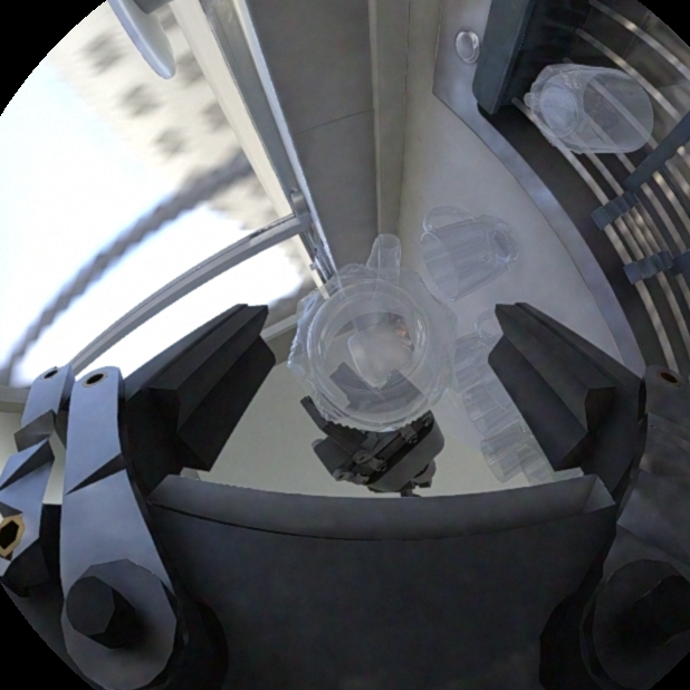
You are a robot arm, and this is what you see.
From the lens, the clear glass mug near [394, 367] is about 0.101 m away.
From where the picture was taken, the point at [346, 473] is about 0.201 m away.
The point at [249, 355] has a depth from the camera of 0.092 m.
